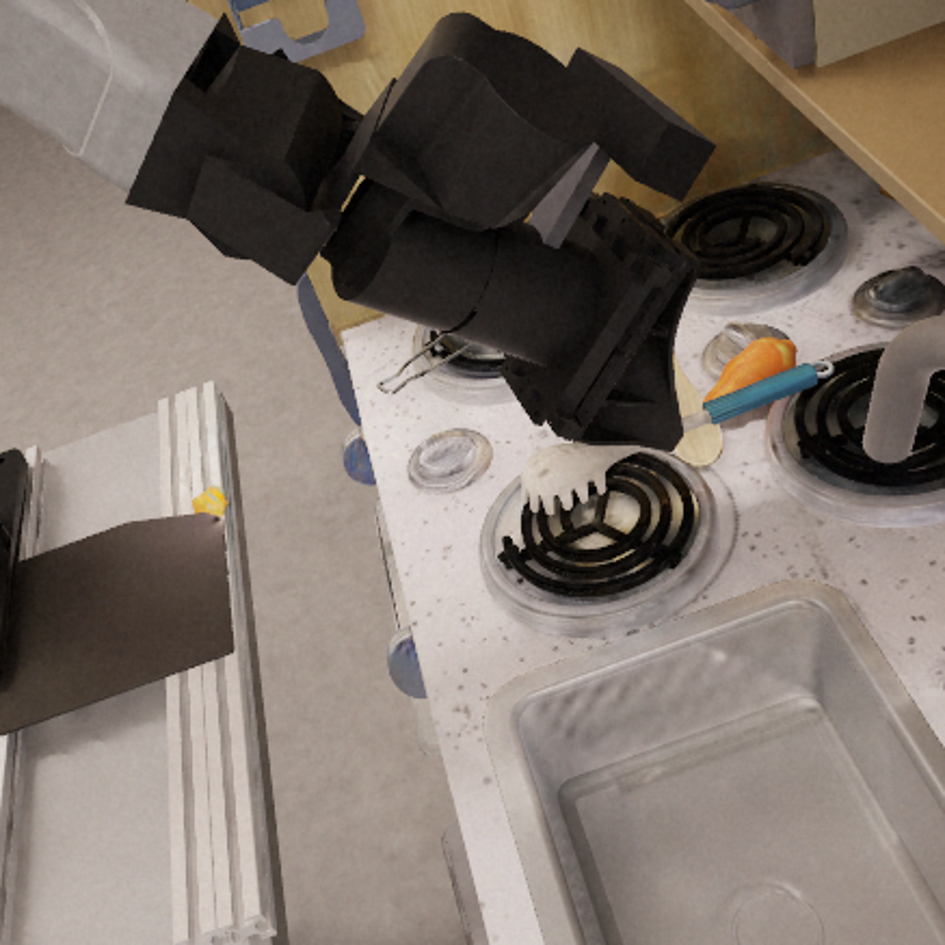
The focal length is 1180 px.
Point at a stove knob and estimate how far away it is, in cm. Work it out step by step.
Position in the image: (444, 457)
Edges: (417, 463), (473, 444)
Size in pixels = √((473 − 417)² + (463 − 444)²) = 59 px
Actual size ≈ 3.5 cm
Distance from the camera = focal length × actual size / size in pixels = 1180 × 3.5 / 59 = 70.0 cm
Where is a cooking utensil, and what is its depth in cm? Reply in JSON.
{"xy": [571, 466], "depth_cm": 58.6}
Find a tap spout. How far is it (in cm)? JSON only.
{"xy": [902, 407], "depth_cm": 43.4}
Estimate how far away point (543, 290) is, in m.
0.50
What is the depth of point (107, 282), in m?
2.31
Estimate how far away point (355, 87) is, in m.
0.74
